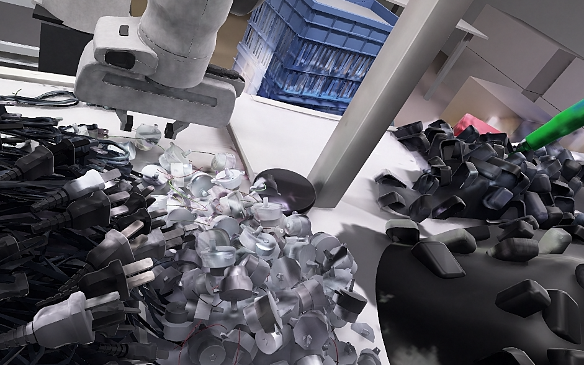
Prompt: Tell me if the black cases at <453, 182> is farther away than the white motor at <144, 130>.
A. No
B. Yes
Response: B. Yes

Prompt: Tell me if the spot at pixel <488, 295> is farther away than the spot at pixel <90, 4>.
A. Yes
B. No
Response: B. No

Prompt: Tell me if the spot at pixel <552, 165> is farther away than the spot at pixel <481, 298>.
A. Yes
B. No
Response: A. Yes

Prompt: Tell me if the spot at pixel <551, 267> is farther away than the spot at pixel <149, 70>.
A. No
B. Yes
Response: B. Yes

Prompt: Give the depth of the spot at pixel <400, 329> relative to the camera.
A. 33.1 inches
B. 20.2 inches
Response: B. 20.2 inches

Prompt: Not the pixel distance, the real one: how far is the white motor at <144, 130> from the black cases at <453, 182>?
A. 14.3 inches
B. 24.3 inches
C. 8.4 inches
D. 4.9 inches
Response: B. 24.3 inches

